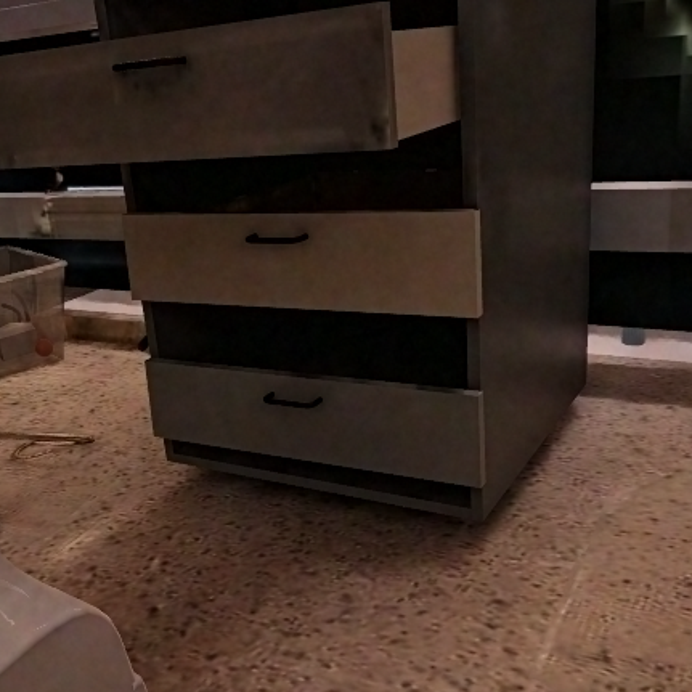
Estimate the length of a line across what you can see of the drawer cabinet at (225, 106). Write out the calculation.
True size ~ 13.9 cm
Endpoints: (214, 25), (232, 156)
Size in pixels = sqrt((232 - 214)**2 + (156 - 25)**2) = 132 px
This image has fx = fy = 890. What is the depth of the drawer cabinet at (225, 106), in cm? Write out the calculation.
Depth = focal length * true size / size in pixels = 890 * 13.9 / 132 = 93.7 cm
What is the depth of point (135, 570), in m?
1.36
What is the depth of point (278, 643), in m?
1.16
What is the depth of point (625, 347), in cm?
206.0
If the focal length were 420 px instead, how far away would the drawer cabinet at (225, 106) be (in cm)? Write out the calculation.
Depth = focal length * true size / size in pixels = 420 * 13.9 / 132 = 44.2 cm
